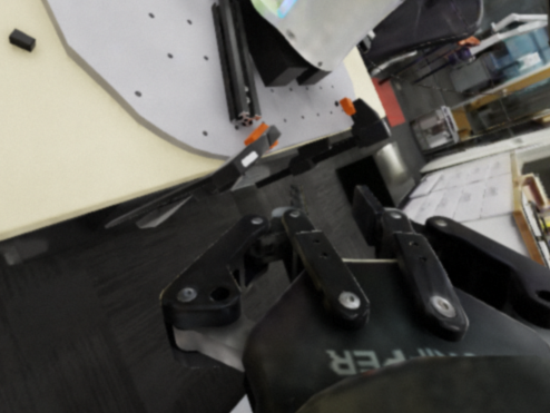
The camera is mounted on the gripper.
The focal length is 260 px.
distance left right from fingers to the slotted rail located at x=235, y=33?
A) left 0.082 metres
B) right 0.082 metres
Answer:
A) left 0.082 metres
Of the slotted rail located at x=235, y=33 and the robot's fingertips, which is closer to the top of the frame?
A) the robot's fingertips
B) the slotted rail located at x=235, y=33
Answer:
B) the slotted rail located at x=235, y=33
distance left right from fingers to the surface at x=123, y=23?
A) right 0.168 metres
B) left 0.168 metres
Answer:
B) left 0.168 metres
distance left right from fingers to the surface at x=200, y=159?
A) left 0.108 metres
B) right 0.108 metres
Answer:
A) left 0.108 metres
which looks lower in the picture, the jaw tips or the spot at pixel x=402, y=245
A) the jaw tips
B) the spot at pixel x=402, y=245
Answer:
B) the spot at pixel x=402, y=245
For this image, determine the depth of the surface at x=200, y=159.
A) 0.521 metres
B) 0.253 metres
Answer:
B) 0.253 metres
